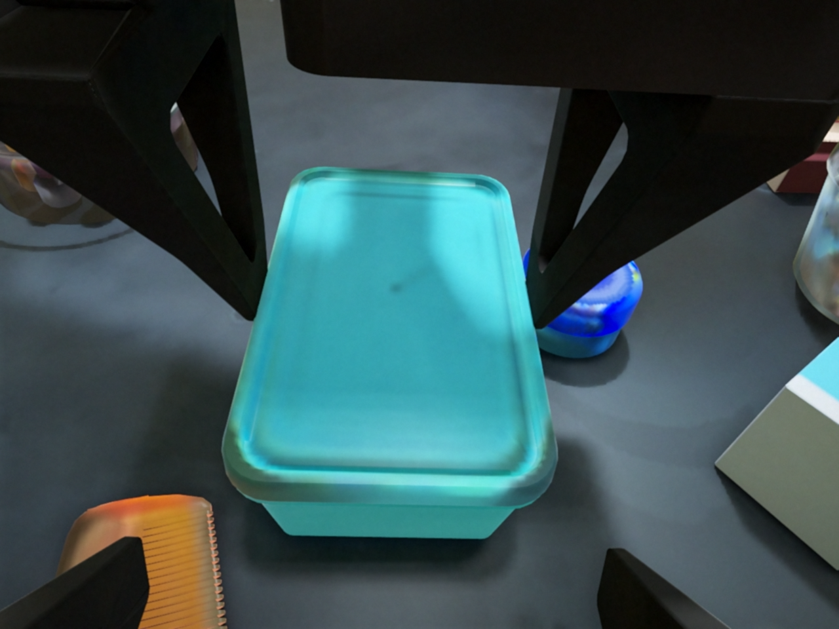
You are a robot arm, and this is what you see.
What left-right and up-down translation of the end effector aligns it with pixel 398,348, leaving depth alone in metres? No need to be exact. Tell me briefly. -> Approximately 0.00 meters right and 0.03 meters up.
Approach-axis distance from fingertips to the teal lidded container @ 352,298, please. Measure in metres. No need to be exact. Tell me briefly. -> 0.05 meters or so.
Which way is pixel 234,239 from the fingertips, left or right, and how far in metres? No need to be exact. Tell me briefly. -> 0.03 meters left, more or less.
